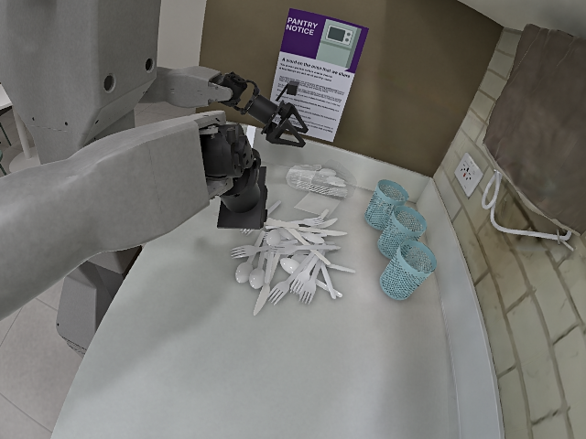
nearer the camera, the point at (x=503, y=105) or the white knife @ (x=264, y=297): point at (x=503, y=105)
the blue cup @ (x=398, y=256) z-depth (mm): 550
depth reading for the white power cord @ (x=498, y=181) (mm): 456
measured depth of the point at (x=260, y=178) (mm): 433
